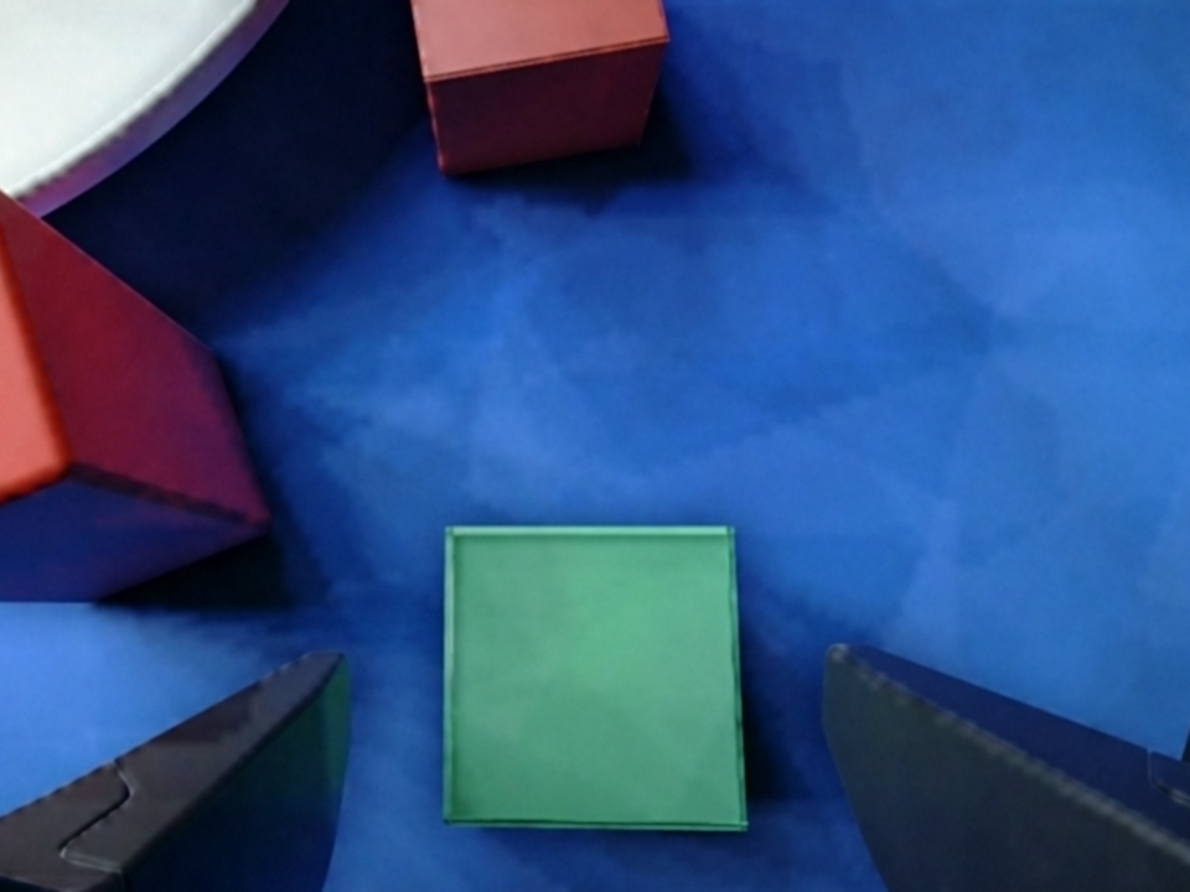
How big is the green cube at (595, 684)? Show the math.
Physical size ~ 3.2 cm
Endpoints: (595, 526), (595, 827)
Size in the image = 827 - 526 = 301 px
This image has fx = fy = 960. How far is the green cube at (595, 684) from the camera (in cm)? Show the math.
Depth = focal length * physical size / size in the image = 960 * 3.2 / 301 = 10.2 cm
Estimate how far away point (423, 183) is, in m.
0.143
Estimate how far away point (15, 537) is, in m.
0.089
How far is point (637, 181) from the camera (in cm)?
14.2
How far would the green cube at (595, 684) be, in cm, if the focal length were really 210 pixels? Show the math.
Depth = focal length * physical size / size in the image = 210 * 3.2 / 301 = 2.2 cm
